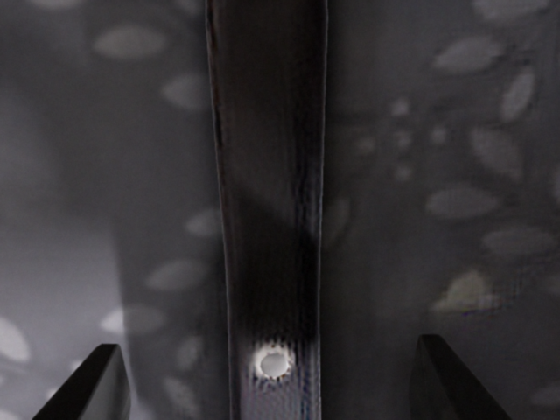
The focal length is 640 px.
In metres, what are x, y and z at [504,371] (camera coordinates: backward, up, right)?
(-0.125, -0.031, 0.044)

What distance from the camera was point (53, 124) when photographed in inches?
4.16

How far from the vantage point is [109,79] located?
0.339ft

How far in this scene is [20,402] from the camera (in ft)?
0.401

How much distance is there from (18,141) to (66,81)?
13mm

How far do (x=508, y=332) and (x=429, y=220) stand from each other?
0.029m

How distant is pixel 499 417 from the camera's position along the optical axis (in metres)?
0.074

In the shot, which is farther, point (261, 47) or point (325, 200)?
point (325, 200)

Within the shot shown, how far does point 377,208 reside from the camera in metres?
0.113

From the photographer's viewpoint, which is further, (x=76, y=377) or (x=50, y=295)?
(x=50, y=295)

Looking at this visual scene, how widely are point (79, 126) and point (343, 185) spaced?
0.045 metres

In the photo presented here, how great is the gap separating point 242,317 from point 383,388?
0.038 m

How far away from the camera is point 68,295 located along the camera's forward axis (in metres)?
0.116

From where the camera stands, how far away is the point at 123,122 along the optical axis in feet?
0.348

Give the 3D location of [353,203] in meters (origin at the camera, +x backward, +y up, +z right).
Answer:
(-0.112, 0.001, 0.013)

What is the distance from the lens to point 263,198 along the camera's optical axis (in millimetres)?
97
